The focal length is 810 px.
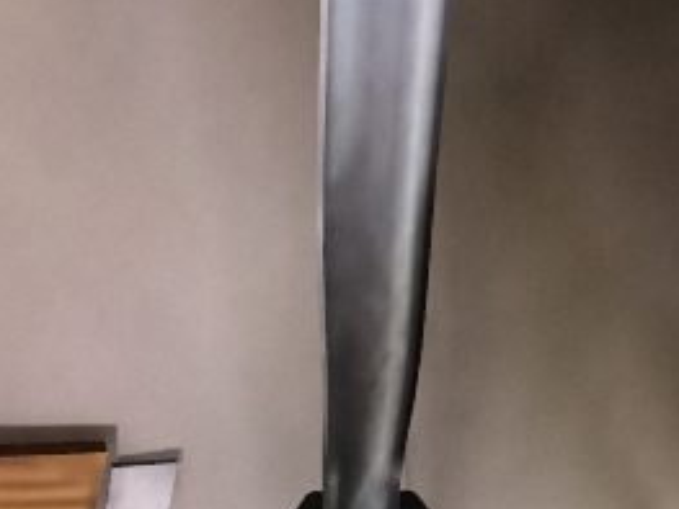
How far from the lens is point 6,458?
0.424ft

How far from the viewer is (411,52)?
6.1 cm

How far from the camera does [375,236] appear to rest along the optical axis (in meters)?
0.071

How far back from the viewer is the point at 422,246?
0.242 feet
